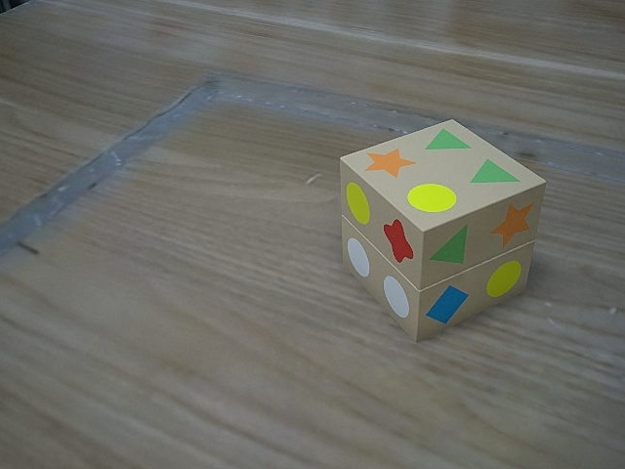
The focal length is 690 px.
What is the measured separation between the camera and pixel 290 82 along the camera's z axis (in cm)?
40.2

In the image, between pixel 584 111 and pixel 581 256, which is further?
pixel 584 111

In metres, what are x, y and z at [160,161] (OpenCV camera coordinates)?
(-0.075, -0.036, 0.341)

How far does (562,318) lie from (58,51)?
0.363 metres

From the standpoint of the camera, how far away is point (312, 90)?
0.393 m

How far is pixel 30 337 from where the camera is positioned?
0.822ft

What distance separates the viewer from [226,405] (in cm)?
22.3

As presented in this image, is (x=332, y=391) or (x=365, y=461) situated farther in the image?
(x=332, y=391)

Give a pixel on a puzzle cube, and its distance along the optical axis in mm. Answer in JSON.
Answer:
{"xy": [455, 250], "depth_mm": 221}

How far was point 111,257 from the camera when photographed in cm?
28.4

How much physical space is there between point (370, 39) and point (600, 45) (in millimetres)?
142

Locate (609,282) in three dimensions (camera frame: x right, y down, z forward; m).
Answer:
(0.112, 0.018, 0.258)

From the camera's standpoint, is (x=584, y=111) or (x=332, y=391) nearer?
(x=332, y=391)

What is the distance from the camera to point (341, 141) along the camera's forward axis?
1.141 feet

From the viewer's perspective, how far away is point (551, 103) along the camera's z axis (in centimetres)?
36.8

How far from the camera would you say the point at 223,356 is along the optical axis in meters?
0.239

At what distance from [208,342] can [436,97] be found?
20.6 cm

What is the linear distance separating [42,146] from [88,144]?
0.94 inches
